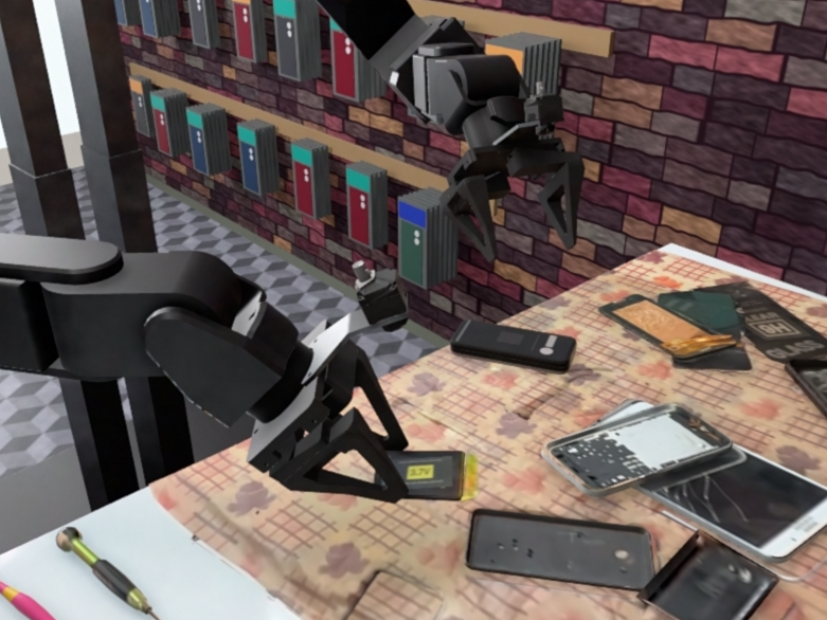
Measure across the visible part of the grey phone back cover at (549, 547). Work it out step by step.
True size ~ 13.3 cm
Edges: (466, 537), (653, 561)
Apparent size = sqrt((653 - 466)**2 + (561 - 537)**2) = 189 px
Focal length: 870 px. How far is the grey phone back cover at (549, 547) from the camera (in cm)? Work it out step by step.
Distance = focal length * true size / apparent size = 870 * 13.3 / 189 = 61.2 cm
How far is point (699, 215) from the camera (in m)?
1.60
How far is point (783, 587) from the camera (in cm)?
60.3
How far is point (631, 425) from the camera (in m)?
0.75
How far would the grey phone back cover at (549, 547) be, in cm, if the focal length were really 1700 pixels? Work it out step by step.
Distance = focal length * true size / apparent size = 1700 * 13.3 / 189 = 119.6 cm
